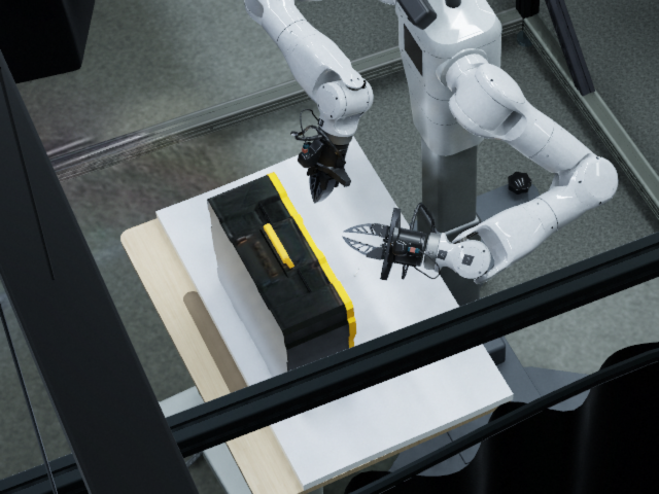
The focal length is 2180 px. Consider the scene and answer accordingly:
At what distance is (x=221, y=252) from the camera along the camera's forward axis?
4.679 m

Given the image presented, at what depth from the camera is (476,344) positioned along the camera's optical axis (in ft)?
10.918

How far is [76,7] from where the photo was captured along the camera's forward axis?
6177 mm

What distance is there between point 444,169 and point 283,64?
1.429 metres

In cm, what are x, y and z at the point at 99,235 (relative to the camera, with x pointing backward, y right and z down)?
(-588.7, -62.0, -3.2)

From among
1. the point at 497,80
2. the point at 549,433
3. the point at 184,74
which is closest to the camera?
the point at 549,433

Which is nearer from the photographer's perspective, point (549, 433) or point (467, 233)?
point (549, 433)

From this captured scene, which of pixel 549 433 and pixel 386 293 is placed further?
pixel 386 293

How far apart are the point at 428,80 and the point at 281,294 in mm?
552

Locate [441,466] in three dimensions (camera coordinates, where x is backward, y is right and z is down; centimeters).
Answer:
(-537.1, 27.5, 54.0)

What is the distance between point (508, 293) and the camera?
10.925ft

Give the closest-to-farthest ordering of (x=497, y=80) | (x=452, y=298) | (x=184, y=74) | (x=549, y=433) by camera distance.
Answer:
(x=549, y=433)
(x=497, y=80)
(x=452, y=298)
(x=184, y=74)

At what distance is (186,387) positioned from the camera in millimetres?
5591

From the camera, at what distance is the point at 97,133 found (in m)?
6.094

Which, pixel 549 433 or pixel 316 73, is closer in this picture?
pixel 549 433

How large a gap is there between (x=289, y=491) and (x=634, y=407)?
1.774 meters

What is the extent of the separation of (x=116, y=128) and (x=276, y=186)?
1.584m

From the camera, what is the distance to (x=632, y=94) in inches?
239.73

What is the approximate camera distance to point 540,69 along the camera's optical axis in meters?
6.157

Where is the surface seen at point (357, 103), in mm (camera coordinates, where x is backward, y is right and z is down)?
(-4503, 58, -296)

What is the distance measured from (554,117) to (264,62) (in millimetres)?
843

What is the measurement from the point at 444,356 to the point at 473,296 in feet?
6.619

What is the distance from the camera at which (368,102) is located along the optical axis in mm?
4522
